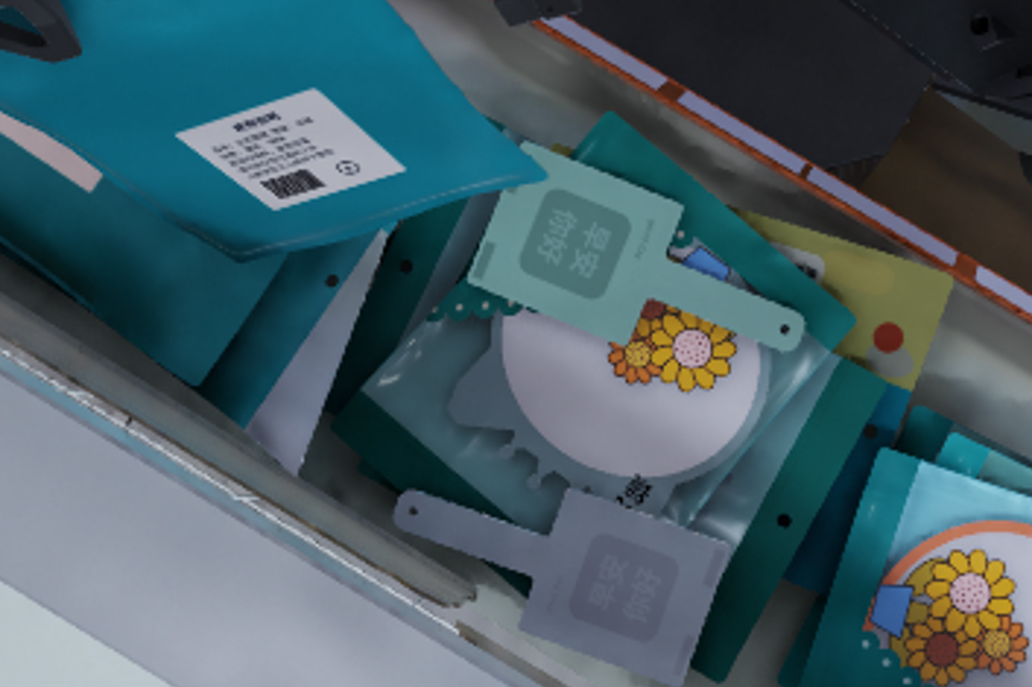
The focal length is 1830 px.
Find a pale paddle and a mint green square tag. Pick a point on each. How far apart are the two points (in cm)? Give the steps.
Pale paddle: at (603, 606), depth: about 97.2 cm
Mint green square tag: at (603, 226), depth: about 96.7 cm
Difference across the image: about 20.1 cm
Depth difference = 97.2 - 96.7 = 0.5 cm
Straight-line distance = sqrt(difference across the image^2 + depth difference^2) = sqrt(20.1^2 + 0.5^2) = 20.1 cm
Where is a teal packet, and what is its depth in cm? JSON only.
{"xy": [191, 109], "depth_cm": 77.9}
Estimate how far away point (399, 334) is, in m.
1.018
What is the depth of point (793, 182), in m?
1.035
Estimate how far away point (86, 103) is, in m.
0.770
